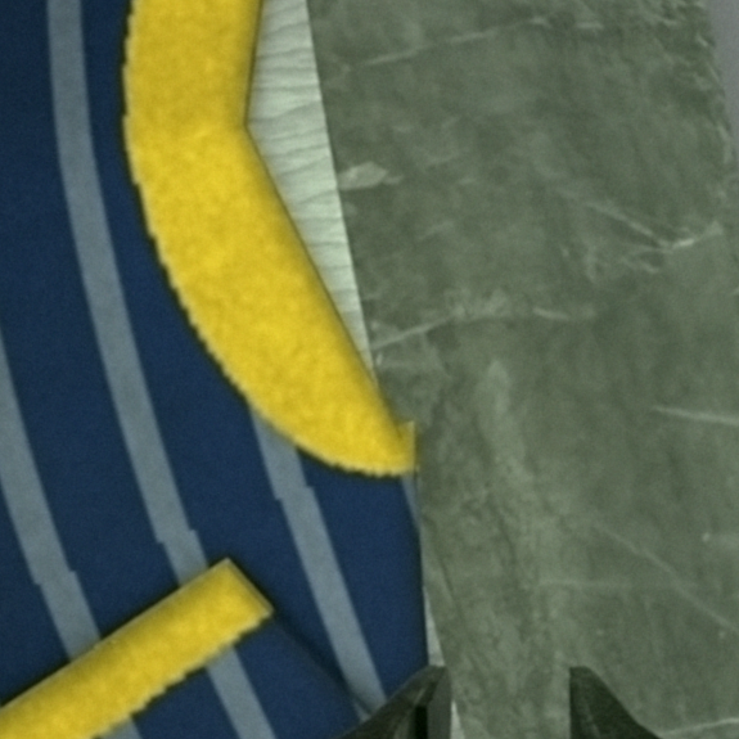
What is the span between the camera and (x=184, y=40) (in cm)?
15.3

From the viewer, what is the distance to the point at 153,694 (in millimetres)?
145

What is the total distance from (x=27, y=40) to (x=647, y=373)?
0.822ft

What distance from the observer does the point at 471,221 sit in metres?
0.28

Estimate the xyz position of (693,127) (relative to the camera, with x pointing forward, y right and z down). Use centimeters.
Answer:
(30.8, 13.3, -11.0)

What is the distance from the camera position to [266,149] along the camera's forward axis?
16.2cm

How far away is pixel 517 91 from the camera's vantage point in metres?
0.29

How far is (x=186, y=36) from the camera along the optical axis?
15.3cm

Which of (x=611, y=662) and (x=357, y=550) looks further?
(x=611, y=662)

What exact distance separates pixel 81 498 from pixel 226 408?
34mm

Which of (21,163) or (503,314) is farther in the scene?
(503,314)

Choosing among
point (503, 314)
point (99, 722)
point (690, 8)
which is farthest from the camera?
point (690, 8)

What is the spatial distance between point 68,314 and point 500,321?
0.567 ft

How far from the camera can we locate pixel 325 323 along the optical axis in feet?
0.53

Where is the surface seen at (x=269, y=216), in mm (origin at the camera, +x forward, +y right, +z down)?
(158, -21, -31)

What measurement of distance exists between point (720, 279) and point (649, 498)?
101mm

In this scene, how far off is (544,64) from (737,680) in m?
0.29

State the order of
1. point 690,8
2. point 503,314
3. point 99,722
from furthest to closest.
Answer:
point 690,8
point 503,314
point 99,722

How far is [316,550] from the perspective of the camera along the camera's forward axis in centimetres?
15.9

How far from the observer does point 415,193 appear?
0.28 meters

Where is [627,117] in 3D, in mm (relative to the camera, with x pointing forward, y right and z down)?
(299, 100, -107)

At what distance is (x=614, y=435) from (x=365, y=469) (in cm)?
16.5

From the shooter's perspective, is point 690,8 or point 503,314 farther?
point 690,8
